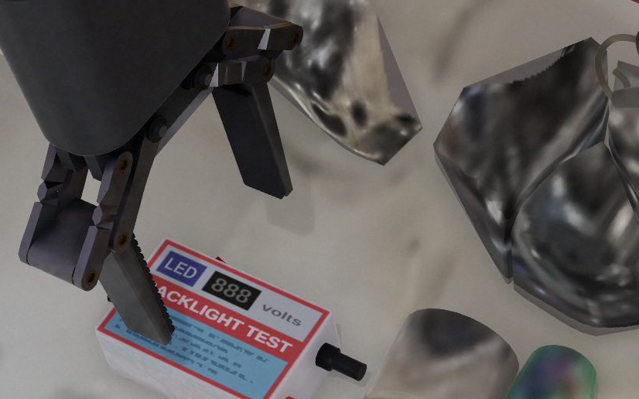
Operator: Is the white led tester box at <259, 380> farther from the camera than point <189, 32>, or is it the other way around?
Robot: the white led tester box at <259, 380>
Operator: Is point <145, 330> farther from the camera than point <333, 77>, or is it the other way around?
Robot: point <333, 77>
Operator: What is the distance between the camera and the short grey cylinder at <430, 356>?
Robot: 799 mm
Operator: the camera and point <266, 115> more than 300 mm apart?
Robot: yep
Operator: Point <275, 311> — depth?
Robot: 847 mm
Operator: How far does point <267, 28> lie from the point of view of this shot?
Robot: 770 mm
